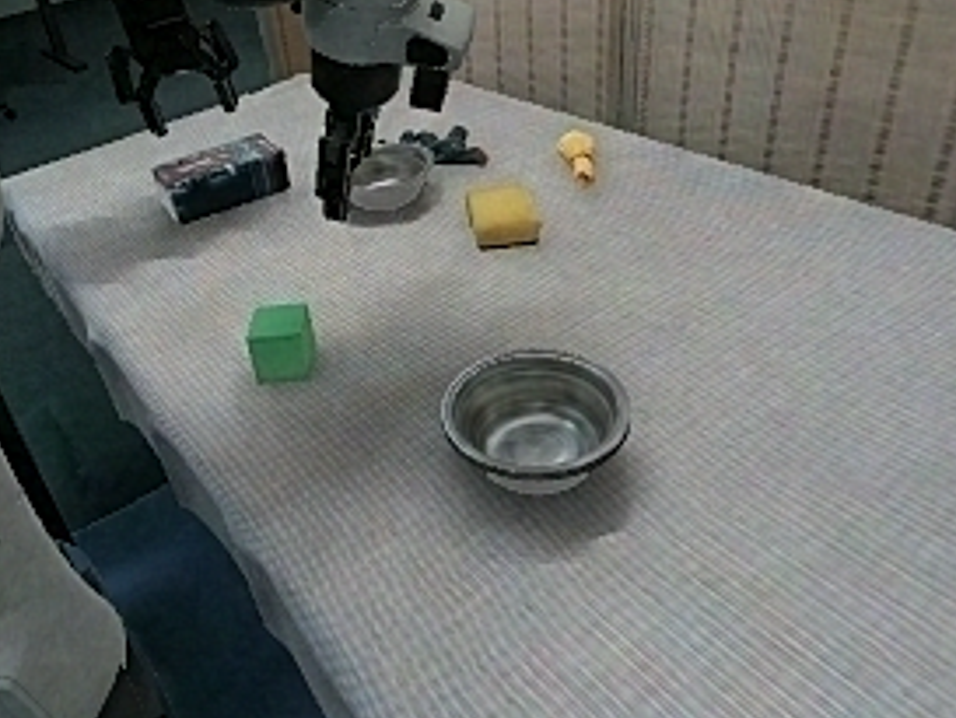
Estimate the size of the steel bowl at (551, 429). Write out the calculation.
Actual span ≈ 13.1 cm
Edges: (442, 411), (630, 411)
Span in the image = 630 - 442 = 188 px
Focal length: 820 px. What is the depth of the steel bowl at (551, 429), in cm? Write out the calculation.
Depth = focal length · actual span / span in the image = 820 · 13.1 / 188 = 57.1 cm
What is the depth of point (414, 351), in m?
0.750
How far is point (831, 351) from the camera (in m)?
0.668
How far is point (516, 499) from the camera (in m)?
0.587
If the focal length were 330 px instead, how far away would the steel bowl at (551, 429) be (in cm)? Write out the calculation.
Depth = focal length · actual span / span in the image = 330 · 13.1 / 188 = 23.0 cm
